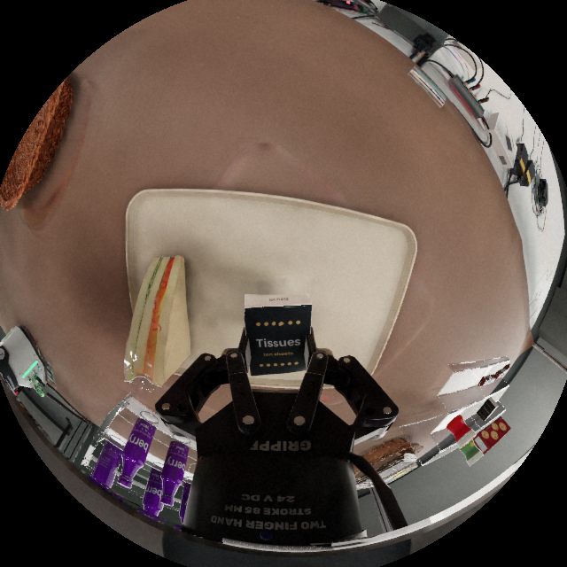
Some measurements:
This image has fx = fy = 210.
Out of pixel (339, 124) and the clear step rack at (440, 443), closest to the camera is pixel (339, 124).
The camera sees pixel (286, 128) at a depth of 0.190 metres.
The direct distance between the red jar at (454, 428) and the clear step rack at (440, 443) works out to 0.053 metres.
In terms of distance to the camera, between pixel (201, 97) and the red jar at (454, 428) the larger belongs to the red jar at (454, 428).
Going straight from the small black box at (272, 345) to the sandwich at (166, 330) covers 0.109 metres.
